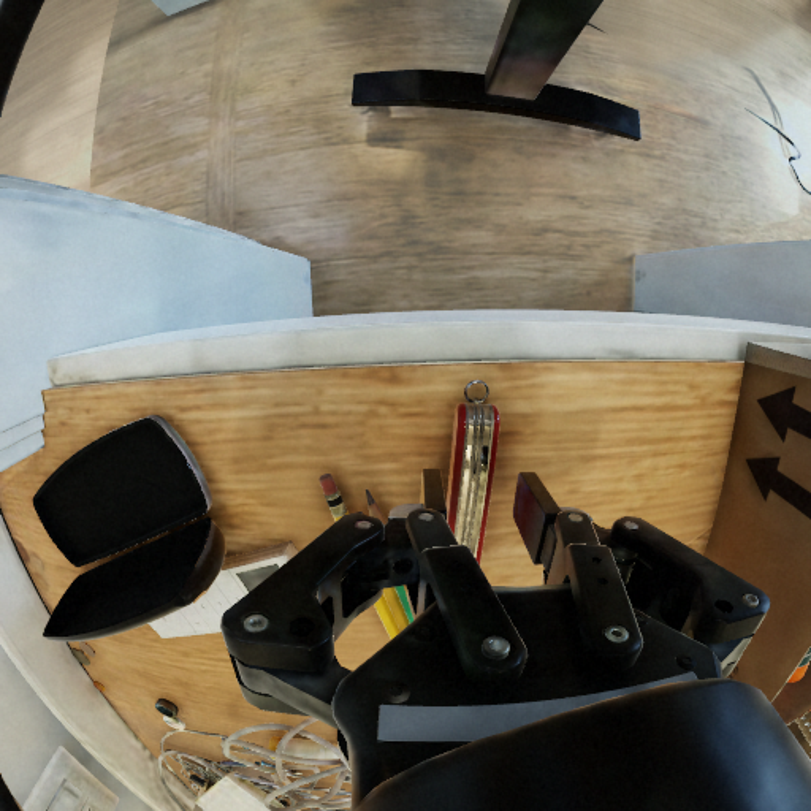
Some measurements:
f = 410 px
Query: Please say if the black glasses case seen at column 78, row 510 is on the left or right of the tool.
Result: left
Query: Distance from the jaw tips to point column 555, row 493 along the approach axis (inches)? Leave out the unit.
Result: 0.9
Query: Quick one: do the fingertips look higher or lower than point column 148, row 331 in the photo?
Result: lower
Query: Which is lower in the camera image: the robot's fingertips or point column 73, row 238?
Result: the robot's fingertips
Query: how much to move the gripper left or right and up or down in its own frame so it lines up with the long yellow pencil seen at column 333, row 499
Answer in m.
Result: 0.064 to the left, then 0.013 down
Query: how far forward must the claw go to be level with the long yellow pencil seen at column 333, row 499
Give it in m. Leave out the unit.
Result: 0.016
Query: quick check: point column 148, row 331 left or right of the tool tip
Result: left
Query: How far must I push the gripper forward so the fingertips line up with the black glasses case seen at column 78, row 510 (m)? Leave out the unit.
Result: 0.022
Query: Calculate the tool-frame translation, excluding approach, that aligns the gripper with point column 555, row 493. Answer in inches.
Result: 1.7 to the right, then 0.6 down
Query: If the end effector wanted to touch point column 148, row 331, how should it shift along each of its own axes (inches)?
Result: 10.0 to the left, then 2.4 up, then 6.1 forward
